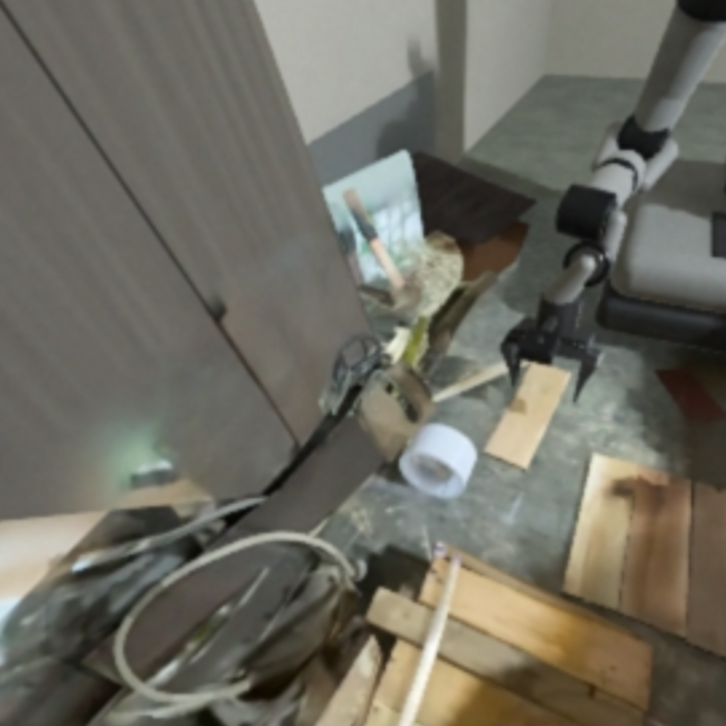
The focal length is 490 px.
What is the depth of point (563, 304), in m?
0.644
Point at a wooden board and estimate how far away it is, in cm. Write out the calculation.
Pixel: (553, 638)
Endpoints: (542, 661), (566, 611)
Apparent span = sqrt((566 - 542)^2 + (661 - 611)^2) = 55 px
Actual span: about 5.4 cm
Distance from the camera = focal length * actual span / apparent span = 490 * 5.4 / 55 = 48.1 cm
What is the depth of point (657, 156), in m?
0.758
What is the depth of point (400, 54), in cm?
110.7
